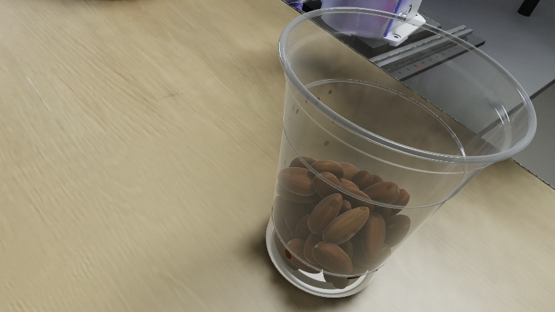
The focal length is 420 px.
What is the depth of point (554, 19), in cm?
112.5
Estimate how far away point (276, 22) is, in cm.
43.0
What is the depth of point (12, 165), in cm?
24.1
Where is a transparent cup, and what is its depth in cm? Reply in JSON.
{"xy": [377, 50], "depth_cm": 20.1}
